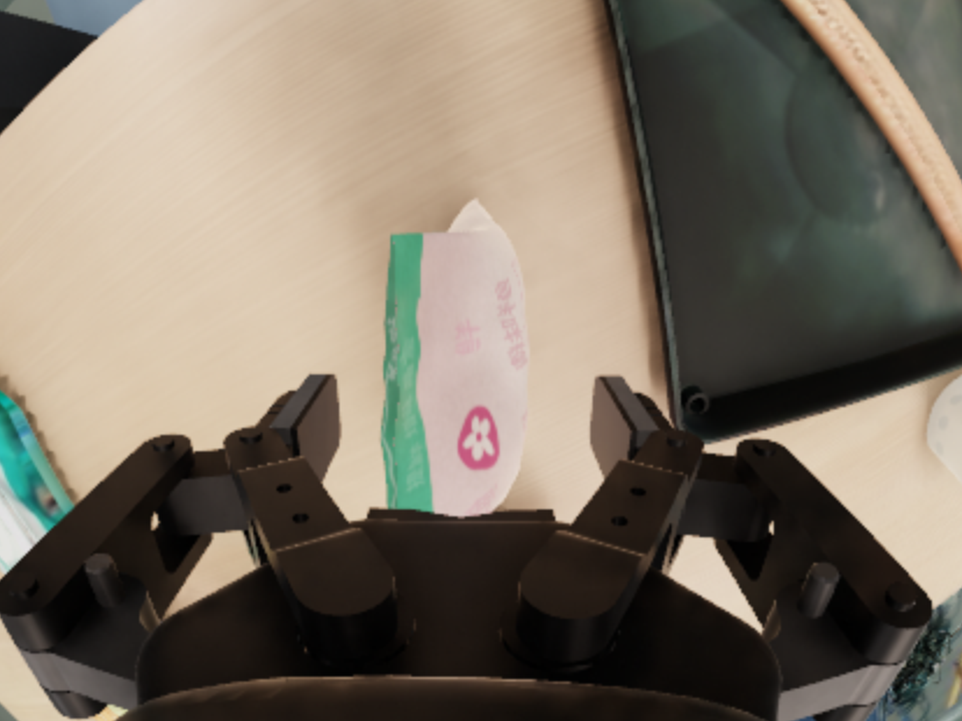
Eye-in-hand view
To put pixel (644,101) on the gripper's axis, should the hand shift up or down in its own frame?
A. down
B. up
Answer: B.
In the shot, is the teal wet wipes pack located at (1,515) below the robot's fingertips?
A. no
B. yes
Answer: B.
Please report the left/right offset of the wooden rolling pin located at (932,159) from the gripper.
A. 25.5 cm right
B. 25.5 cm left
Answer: A.
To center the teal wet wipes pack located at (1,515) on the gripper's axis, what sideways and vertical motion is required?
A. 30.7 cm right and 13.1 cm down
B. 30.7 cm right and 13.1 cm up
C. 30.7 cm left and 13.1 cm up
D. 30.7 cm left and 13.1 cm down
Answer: D.
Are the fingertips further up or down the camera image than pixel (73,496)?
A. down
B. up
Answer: B.
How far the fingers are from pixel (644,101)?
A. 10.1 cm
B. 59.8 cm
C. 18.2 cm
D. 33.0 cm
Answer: C.
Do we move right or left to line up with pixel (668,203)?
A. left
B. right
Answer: B.
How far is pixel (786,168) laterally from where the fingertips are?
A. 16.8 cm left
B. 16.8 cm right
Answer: B.
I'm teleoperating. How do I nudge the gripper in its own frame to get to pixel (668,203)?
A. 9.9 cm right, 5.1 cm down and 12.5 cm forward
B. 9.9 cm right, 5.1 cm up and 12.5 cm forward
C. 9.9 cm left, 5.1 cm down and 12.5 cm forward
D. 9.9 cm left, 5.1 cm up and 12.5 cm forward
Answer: B.
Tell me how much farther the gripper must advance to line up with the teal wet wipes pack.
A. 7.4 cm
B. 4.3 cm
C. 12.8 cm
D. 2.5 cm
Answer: A.
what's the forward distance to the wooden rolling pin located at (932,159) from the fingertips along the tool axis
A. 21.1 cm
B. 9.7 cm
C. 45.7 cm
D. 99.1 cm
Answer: B.
